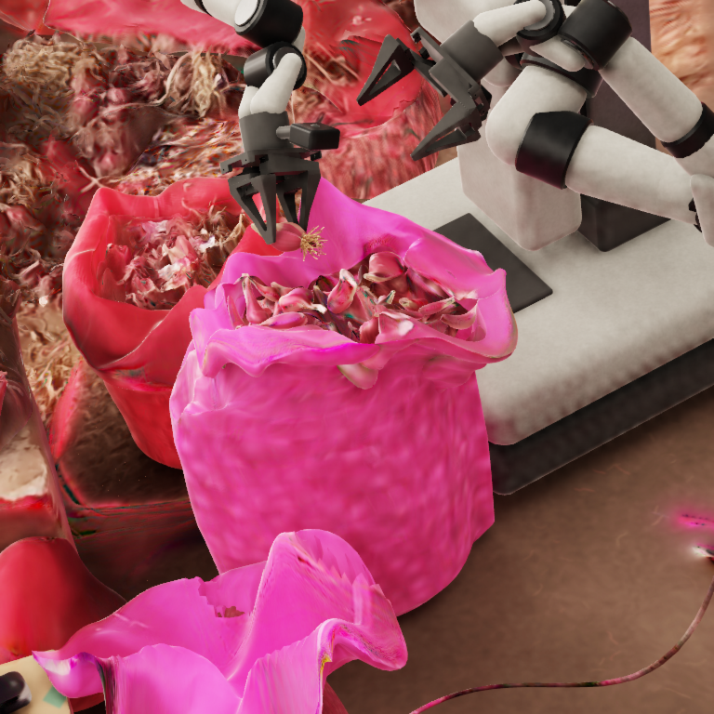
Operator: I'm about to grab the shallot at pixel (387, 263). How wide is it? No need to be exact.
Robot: 4cm
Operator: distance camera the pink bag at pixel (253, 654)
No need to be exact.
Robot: 276cm
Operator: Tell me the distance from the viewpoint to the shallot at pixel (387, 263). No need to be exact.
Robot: 290cm
